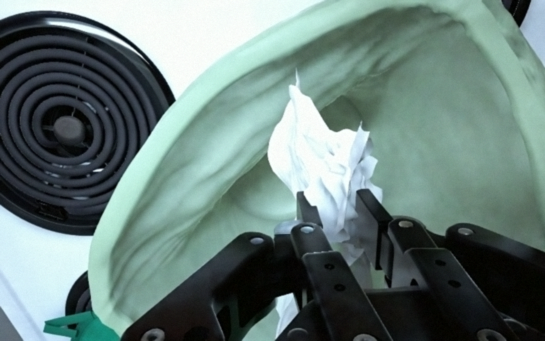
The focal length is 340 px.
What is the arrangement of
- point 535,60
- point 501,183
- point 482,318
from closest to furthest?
point 482,318 < point 535,60 < point 501,183

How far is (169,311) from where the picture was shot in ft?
0.276

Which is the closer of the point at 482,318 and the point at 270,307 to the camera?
the point at 482,318

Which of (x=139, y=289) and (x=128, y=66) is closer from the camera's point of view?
(x=139, y=289)

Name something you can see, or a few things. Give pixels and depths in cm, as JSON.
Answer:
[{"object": "large coil stove burner", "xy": [64, 131], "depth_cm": 36.7}]

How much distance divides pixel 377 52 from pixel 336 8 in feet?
0.175

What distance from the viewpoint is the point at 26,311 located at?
0.447m

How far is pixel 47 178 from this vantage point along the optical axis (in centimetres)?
38.1

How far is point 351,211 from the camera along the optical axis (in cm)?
13.9

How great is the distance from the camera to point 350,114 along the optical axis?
1.206ft

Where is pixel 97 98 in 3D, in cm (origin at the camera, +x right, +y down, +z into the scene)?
(-20.1, -8.3, 39.7)

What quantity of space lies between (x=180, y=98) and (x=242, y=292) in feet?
0.398

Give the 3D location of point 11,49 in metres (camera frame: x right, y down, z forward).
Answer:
(-0.257, -0.119, 0.339)

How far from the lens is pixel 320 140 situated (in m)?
0.156

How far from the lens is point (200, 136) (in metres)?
0.212

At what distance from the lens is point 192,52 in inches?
13.99

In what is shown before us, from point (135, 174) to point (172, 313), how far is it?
0.131 metres

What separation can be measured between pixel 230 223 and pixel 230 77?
198mm
